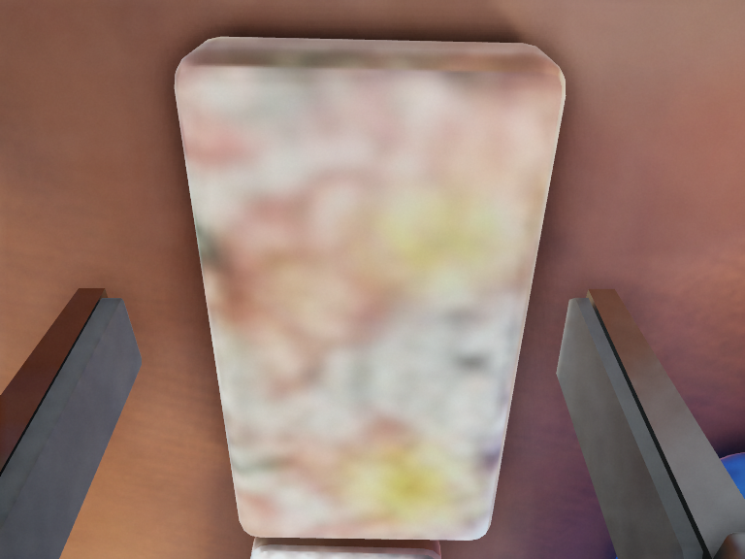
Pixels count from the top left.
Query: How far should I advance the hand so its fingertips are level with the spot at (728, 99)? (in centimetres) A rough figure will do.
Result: 3
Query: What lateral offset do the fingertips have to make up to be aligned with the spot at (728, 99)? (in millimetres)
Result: right: 64
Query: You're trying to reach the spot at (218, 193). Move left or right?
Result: left
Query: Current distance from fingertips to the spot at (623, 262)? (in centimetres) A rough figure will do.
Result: 6
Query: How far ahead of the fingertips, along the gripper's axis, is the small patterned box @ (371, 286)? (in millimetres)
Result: 7
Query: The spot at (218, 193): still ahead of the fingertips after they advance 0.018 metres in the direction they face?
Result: no
